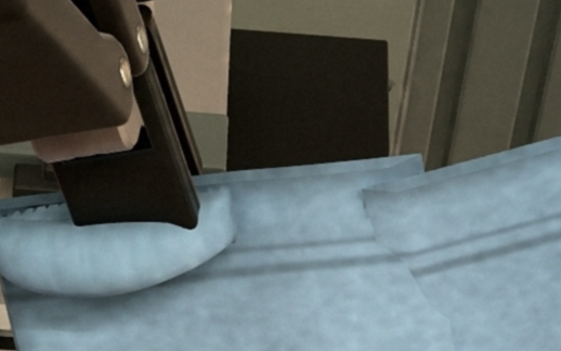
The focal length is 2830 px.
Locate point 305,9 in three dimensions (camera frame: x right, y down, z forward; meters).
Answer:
(0.022, -0.143, 2.434)

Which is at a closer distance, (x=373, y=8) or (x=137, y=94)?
(x=137, y=94)

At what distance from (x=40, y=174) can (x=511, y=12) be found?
0.508 meters

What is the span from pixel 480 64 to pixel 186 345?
0.857 metres

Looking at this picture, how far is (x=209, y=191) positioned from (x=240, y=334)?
3.0 cm

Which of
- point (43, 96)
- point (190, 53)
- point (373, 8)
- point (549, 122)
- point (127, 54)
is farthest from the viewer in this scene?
point (373, 8)

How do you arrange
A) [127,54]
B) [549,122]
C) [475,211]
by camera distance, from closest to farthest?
[127,54], [475,211], [549,122]

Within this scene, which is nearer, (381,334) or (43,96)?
(43,96)

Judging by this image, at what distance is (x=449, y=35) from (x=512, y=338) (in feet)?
2.808

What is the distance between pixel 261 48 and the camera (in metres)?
2.163

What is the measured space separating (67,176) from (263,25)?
6.323 ft

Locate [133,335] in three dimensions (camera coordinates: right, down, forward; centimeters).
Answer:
(-2.7, 2.9, 52.1)

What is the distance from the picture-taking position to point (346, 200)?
506mm

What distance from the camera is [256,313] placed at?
0.517 metres

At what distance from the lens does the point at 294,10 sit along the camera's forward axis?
7.980ft

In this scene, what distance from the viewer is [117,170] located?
491 millimetres

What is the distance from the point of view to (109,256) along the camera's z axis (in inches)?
19.46

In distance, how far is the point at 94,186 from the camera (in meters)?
0.494

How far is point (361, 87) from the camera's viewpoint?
84.36 inches

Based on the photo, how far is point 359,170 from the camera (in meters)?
0.503

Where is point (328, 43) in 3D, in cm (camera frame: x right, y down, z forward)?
(3.7, -10.1, 217.3)

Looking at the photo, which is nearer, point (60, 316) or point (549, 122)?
point (60, 316)
